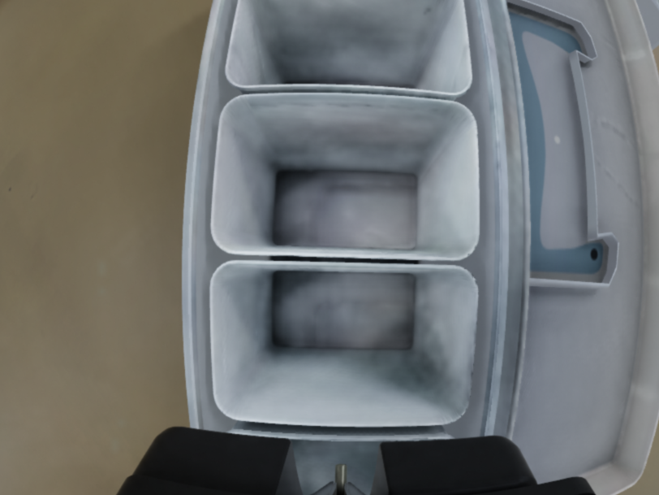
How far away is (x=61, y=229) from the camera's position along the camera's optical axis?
22.4cm

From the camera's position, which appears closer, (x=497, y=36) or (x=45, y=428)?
(x=497, y=36)

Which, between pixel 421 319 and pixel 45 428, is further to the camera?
pixel 45 428

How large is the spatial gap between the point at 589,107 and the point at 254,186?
168 mm

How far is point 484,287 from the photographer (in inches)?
4.67

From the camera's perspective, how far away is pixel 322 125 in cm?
14.5

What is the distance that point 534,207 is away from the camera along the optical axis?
13.3 centimetres

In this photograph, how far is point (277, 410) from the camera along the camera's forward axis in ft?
0.41

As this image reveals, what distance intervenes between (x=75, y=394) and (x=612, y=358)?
349 millimetres

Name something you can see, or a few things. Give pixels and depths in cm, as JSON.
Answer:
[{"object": "rectangular container", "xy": [280, 181], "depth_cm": 21.2}]

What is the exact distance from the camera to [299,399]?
135 mm

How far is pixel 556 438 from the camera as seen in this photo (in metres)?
0.13

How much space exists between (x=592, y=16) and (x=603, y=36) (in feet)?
0.04

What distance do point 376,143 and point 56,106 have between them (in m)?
0.26

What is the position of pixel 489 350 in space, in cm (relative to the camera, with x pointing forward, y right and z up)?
(11.1, 5.3, -3.4)

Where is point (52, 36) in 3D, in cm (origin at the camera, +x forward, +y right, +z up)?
(23.1, -25.4, 19.5)

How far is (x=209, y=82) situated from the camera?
117 mm

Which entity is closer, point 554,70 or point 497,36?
point 497,36
